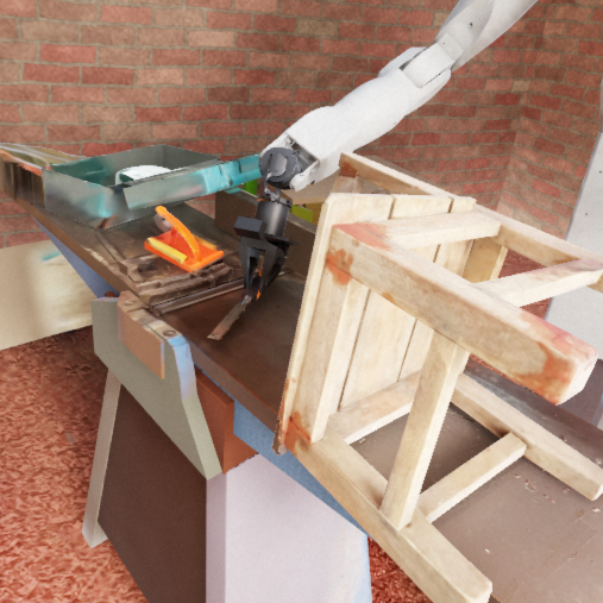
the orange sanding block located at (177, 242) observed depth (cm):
103
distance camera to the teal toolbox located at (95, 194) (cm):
108
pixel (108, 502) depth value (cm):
126
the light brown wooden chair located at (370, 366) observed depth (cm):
67
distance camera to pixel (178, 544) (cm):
103
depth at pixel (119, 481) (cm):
119
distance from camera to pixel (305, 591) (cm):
110
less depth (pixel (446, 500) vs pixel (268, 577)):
pixel (446, 500)
